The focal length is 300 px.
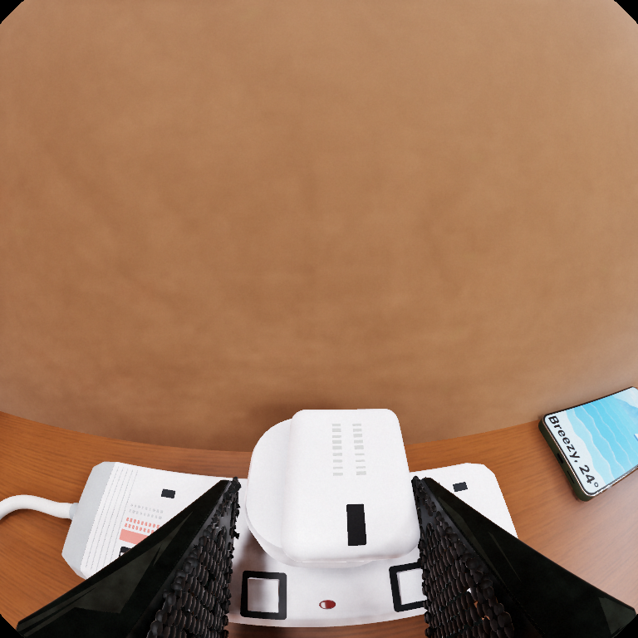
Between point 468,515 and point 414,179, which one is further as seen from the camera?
point 414,179

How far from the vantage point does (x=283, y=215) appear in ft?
0.29

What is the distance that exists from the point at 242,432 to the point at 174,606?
0.376ft

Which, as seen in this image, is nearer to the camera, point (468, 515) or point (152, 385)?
point (468, 515)

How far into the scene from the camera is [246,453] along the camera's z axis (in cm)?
15.7

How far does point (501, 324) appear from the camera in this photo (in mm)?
115

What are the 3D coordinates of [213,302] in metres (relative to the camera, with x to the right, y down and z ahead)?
(-0.038, -0.006, 0.103)

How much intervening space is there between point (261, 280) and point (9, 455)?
0.24 meters

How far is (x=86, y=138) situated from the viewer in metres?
0.07

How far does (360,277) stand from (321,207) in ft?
0.09

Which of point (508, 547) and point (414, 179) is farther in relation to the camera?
point (414, 179)

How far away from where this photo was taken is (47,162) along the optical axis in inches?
2.61

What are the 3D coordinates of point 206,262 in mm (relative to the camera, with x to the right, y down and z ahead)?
(-38, -19, 95)

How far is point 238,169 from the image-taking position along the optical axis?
0.08m

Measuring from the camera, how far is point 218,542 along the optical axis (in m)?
0.06

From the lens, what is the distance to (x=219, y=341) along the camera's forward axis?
113 millimetres

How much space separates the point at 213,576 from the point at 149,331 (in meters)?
0.09
